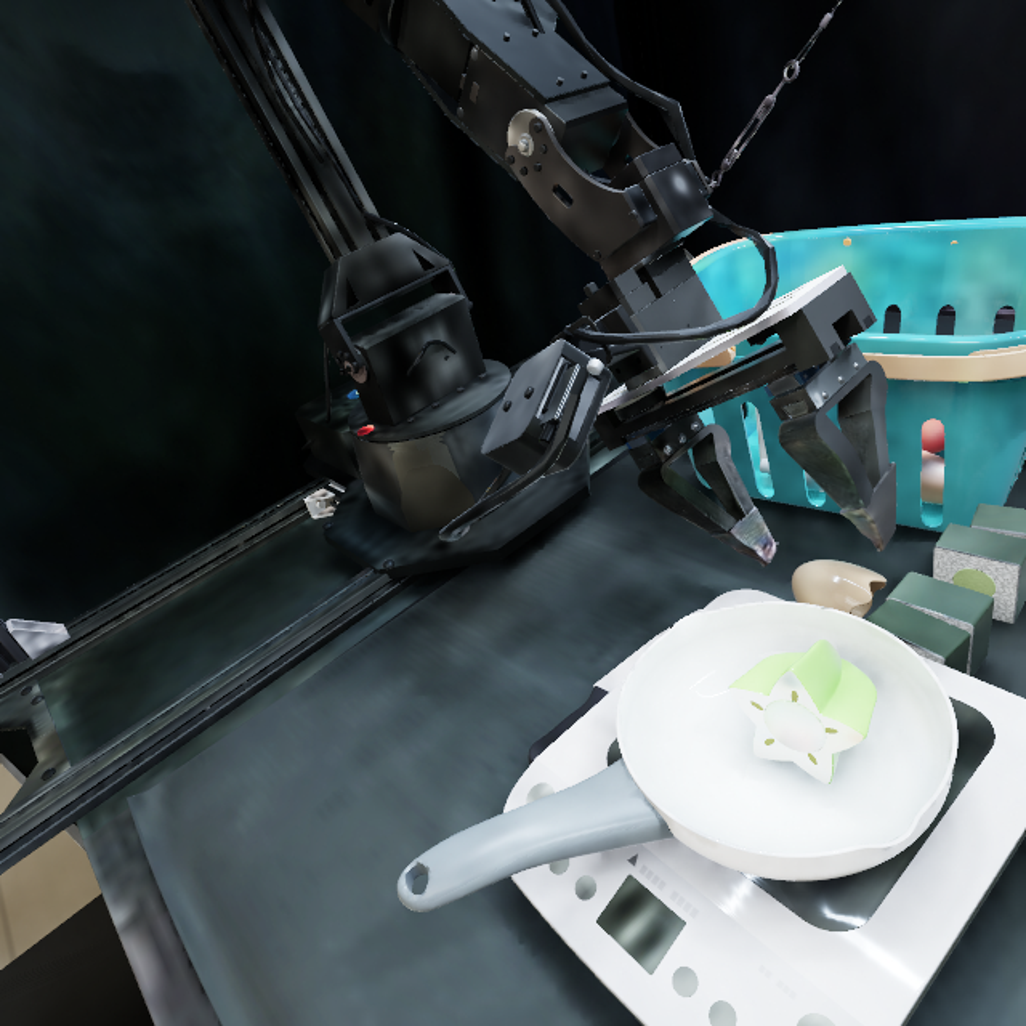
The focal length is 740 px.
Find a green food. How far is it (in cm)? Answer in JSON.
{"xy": [787, 699], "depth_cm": 26.7}
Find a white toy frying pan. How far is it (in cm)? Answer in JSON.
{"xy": [778, 808], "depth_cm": 27.0}
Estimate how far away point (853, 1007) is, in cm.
21.7
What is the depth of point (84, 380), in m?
0.521
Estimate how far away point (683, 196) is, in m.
0.308
